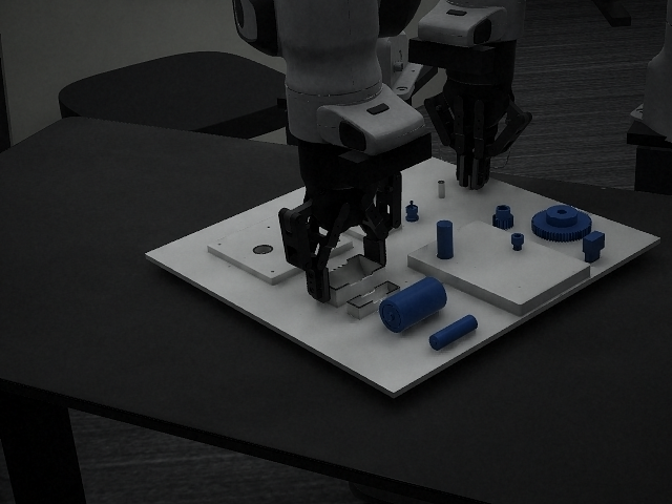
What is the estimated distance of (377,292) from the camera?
1.17 m

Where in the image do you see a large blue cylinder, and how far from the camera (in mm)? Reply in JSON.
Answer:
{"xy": [422, 297], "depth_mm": 1111}

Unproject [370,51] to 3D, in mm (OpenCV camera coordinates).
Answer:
(30, -176, 1058)

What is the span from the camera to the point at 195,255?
127.8 centimetres

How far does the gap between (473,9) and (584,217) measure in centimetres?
24.8

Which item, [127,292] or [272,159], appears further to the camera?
[272,159]

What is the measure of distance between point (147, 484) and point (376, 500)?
429mm

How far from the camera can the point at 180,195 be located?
147.2 cm

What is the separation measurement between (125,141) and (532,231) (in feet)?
2.08

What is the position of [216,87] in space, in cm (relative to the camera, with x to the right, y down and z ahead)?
(-26.1, -36.0, 263.5)

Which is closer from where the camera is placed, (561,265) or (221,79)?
(561,265)

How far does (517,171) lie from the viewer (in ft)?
10.88

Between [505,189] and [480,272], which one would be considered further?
[505,189]

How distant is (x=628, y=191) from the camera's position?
1.40 metres

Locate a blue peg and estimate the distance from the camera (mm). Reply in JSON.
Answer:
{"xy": [443, 225], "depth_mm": 1191}

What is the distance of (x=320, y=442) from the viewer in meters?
1.00

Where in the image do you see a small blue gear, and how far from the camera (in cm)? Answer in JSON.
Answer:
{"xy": [505, 215], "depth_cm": 128.0}

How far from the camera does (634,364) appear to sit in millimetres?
1079

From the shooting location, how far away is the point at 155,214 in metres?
1.43

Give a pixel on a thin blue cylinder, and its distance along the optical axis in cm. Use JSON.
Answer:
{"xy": [442, 338], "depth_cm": 107.6}

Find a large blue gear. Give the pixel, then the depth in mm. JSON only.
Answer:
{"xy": [559, 226], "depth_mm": 1258}

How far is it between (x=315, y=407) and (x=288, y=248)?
0.16 metres
